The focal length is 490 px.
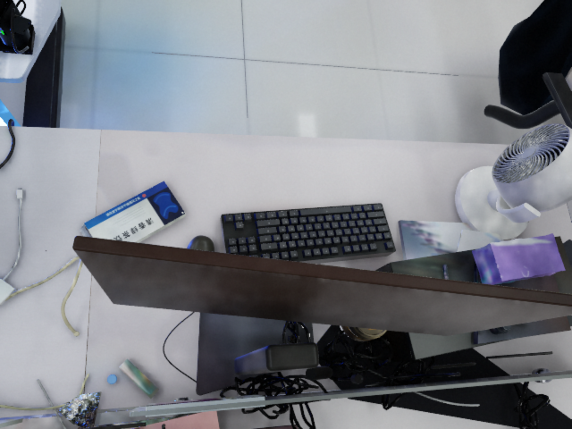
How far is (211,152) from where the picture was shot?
113.8 cm

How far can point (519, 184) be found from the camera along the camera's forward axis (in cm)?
101.5

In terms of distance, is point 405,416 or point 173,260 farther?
point 405,416

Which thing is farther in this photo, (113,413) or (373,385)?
(373,385)

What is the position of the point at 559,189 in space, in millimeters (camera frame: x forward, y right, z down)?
(986, 545, -49)

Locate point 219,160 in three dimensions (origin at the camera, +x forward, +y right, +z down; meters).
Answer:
(1.136, -0.153, -0.124)

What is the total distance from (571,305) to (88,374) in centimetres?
81.6

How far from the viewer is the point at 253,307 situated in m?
0.697

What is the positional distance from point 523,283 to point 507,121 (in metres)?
0.895

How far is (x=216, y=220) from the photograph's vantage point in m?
1.089

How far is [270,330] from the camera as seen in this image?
1.031 meters

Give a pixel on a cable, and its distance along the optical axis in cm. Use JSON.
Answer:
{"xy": [73, 283], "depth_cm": 89.8}

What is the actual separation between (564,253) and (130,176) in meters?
0.986

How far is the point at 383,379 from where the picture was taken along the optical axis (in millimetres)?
1052

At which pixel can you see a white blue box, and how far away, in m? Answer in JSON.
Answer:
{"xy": [131, 226], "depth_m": 1.023}

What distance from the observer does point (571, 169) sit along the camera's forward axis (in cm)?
97.4

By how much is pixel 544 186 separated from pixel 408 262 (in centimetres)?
30.8

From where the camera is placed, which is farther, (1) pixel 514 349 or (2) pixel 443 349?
(1) pixel 514 349

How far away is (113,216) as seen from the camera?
1.021m
